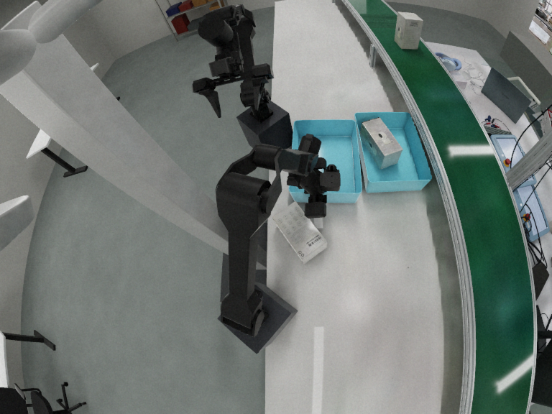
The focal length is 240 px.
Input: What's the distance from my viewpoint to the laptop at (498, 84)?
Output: Somewhere near 83.1 cm.
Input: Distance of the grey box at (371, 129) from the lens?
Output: I'd estimate 80.7 cm.
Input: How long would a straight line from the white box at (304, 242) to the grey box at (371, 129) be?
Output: Looks like 48.8 cm.
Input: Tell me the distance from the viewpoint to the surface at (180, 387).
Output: The camera is 129.8 cm from the surface at (180, 387).
